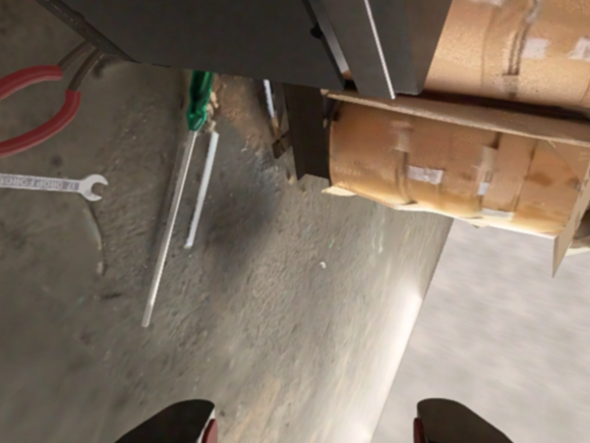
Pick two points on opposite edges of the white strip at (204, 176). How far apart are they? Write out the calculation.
Real size ≈ 20.0 cm
Edge pixels: (189, 245), (215, 133)
Size in pixels = √((215 - 189)² + (245 - 133)²) = 115 px
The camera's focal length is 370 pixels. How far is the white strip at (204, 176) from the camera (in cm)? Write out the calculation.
Depth = focal length · real size / size in pixels = 370 · 20.0 / 115 = 64.3 cm
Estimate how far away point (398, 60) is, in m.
0.128
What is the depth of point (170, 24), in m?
0.152
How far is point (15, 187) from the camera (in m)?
0.392
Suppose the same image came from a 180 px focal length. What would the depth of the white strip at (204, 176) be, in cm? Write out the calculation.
Depth = focal length · real size / size in pixels = 180 · 20.0 / 115 = 31.3 cm
